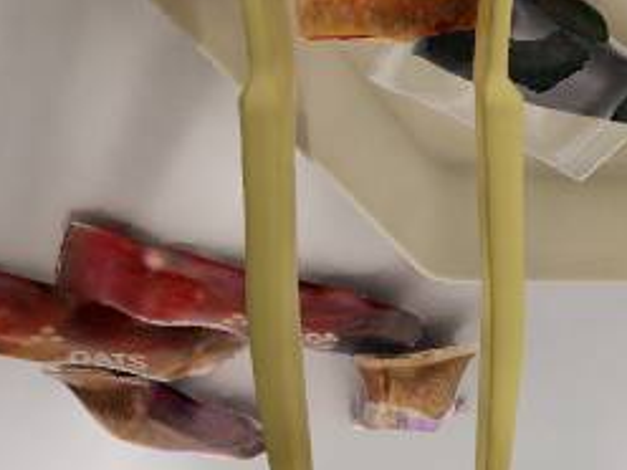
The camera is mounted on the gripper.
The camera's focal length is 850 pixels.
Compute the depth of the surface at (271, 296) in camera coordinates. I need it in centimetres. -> 10 centimetres
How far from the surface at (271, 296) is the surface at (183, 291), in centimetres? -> 14 centimetres
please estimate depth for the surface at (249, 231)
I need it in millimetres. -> 96 millimetres
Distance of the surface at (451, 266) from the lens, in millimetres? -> 183 millimetres
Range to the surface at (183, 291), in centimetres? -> 24 centimetres
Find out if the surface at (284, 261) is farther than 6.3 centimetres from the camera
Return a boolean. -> true
